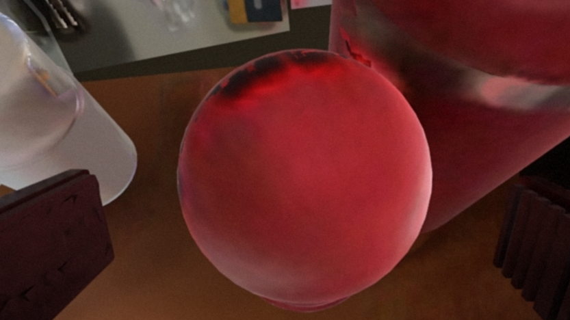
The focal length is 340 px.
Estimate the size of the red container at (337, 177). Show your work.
Physical size: about 6.2 cm
Opposite edges: (214, 86), (394, 266)
Size in pixels = sqrt((394 - 214)^2 + (266 - 86)^2) = 255 px
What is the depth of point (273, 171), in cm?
7.0
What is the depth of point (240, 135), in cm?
7.2
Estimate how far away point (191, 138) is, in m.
0.08
